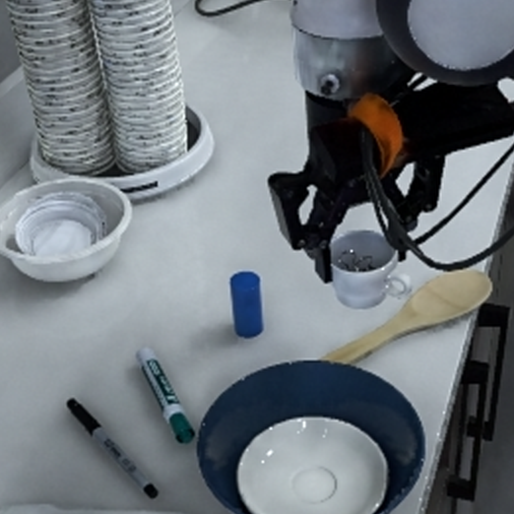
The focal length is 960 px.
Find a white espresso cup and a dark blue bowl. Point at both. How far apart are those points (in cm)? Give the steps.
White espresso cup: at (373, 290), depth ≈ 78.6 cm
Dark blue bowl: at (321, 398), depth ≈ 81.4 cm
Gap across the image ≈ 10.1 cm
Depth gap = 81.4 - 78.6 = 2.8 cm
Distance = sqrt(gap across the image^2 + depth gap^2) = sqrt(10.1^2 + 2.8^2) = 10.5 cm
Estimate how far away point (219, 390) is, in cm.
87.9
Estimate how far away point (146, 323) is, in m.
0.960
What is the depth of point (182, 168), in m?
1.146
